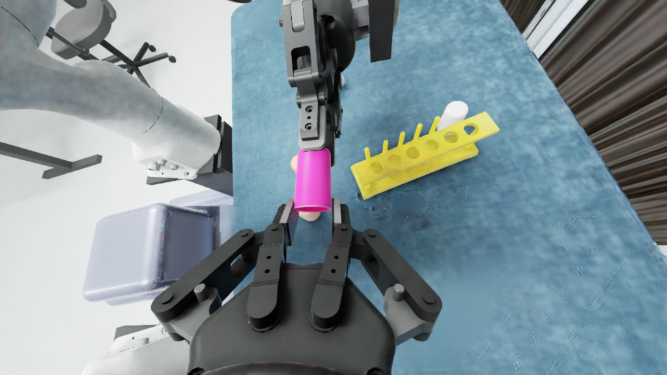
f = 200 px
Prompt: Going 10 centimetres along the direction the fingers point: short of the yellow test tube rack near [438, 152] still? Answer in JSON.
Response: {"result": true}

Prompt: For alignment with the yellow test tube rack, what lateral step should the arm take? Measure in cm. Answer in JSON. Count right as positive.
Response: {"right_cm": 18}

